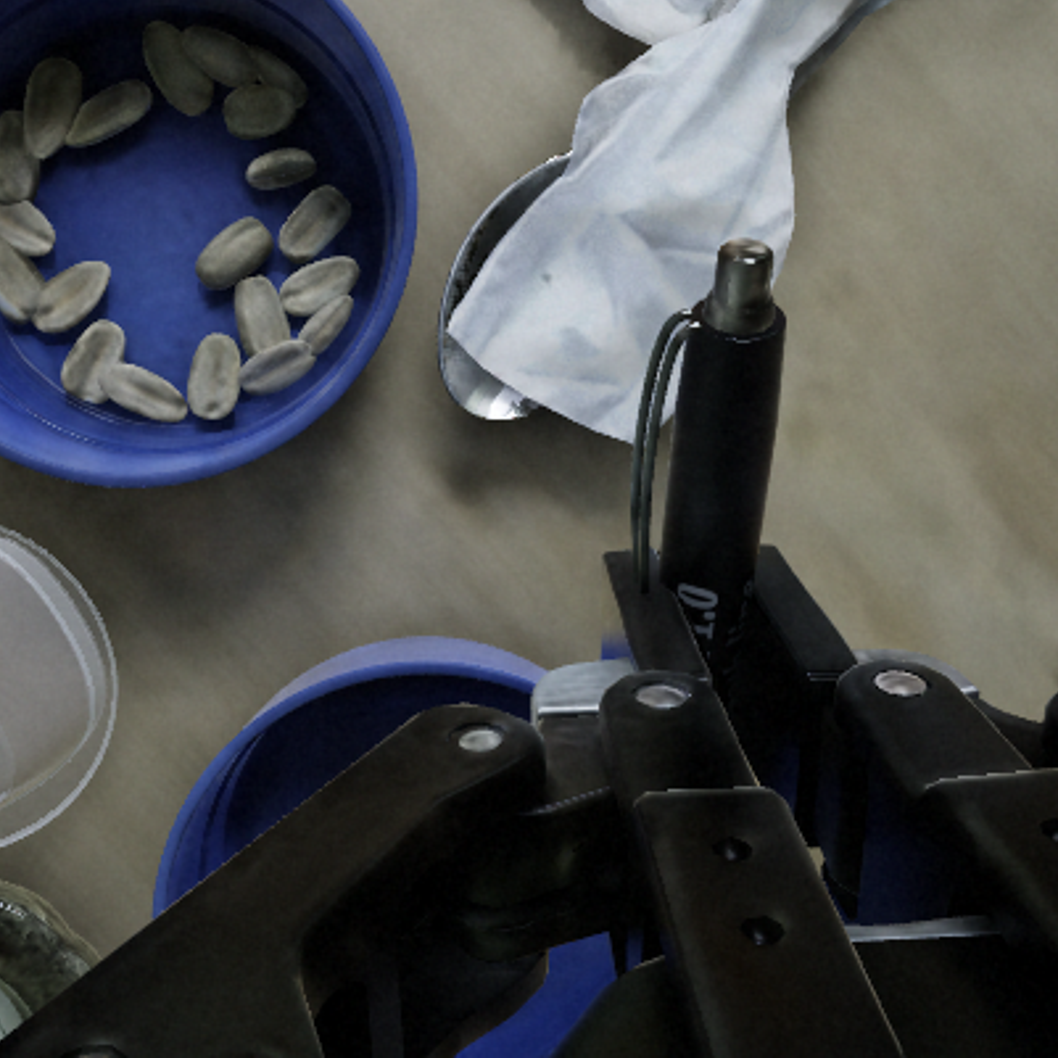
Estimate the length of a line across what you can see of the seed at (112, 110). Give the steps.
Physical span ≈ 2.0 cm
Opposite edges: (68, 133), (150, 92)
Span in pixels = √((150 − 68)² + (133 − 92)²) = 92 px
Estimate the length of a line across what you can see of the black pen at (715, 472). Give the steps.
Physical span ≈ 1.5 cm
Opposite edges: (633, 461), (769, 480)
Span in pixels = √((769 − 633)² + (480 − 461)²) = 137 px
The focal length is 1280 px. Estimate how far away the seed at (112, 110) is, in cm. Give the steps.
Distance = focal length × physical span ÷ span in pixels = 1280 × 2.0 ÷ 92 = 27.8 cm
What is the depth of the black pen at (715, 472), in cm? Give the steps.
Distance = focal length × physical span ÷ span in pixels = 1280 × 1.5 ÷ 137 = 14.0 cm
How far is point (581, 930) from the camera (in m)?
0.121
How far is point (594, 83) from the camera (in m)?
0.285
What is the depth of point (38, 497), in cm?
29.2
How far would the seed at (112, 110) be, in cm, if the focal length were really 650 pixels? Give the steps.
Distance = focal length × physical span ÷ span in pixels = 650 × 2.0 ÷ 92 = 14.1 cm
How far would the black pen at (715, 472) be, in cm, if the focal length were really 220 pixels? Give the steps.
Distance = focal length × physical span ÷ span in pixels = 220 × 1.5 ÷ 137 = 2.4 cm
